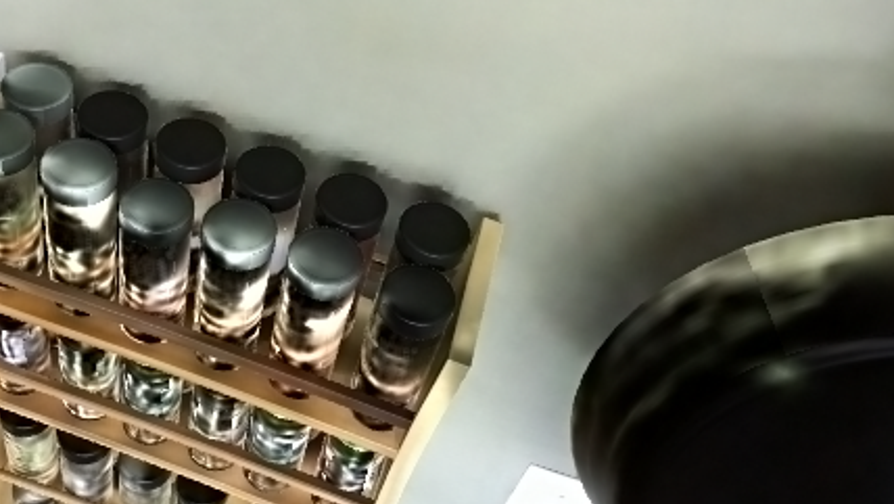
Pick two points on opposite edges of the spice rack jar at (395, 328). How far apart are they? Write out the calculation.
True size ≈ 3.9 cm
Edges: (369, 319), (438, 345)
Size in the image = √((438 - 369)² + (345 - 319)²) = 74 px
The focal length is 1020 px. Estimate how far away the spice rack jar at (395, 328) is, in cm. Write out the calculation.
Distance = focal length · true size / size in the image = 1020 · 3.9 / 74 = 53.8 cm
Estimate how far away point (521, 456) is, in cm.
76.7
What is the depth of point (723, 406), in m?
0.424
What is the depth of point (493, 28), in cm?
51.0
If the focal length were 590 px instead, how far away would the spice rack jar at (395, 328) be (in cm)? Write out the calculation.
Distance = focal length · true size / size in the image = 590 · 3.9 / 74 = 31.1 cm
